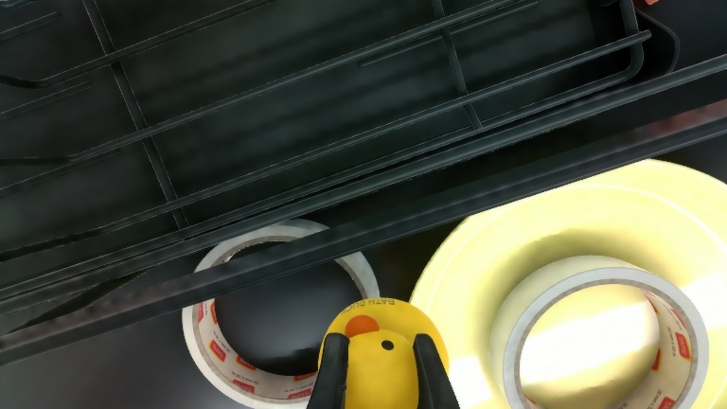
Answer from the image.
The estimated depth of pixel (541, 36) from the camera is 15 cm.
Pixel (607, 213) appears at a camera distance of 17 cm.
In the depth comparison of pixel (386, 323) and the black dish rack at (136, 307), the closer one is the black dish rack at (136, 307).
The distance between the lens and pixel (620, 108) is 17 cm.
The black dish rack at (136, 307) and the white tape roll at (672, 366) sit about 22 cm from each other.
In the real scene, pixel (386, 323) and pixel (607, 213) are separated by 12 cm, point to point.
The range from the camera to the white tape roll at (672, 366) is 17 cm.
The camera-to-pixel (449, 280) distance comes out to 18 cm.
